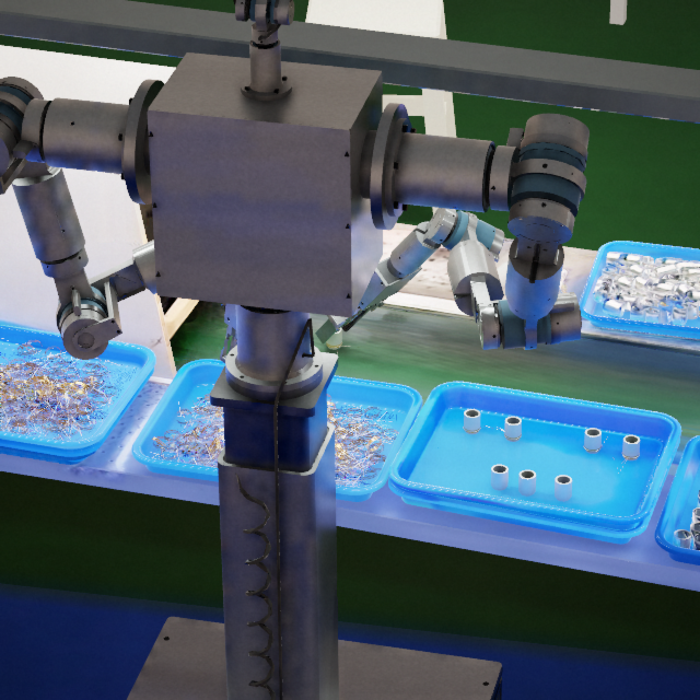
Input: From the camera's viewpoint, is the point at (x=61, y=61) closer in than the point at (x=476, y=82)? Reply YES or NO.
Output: NO.
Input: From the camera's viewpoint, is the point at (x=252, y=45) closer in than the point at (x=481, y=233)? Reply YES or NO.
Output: YES.
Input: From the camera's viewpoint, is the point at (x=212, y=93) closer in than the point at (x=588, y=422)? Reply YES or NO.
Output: YES.
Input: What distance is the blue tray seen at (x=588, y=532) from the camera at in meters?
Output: Approximately 3.94 metres.
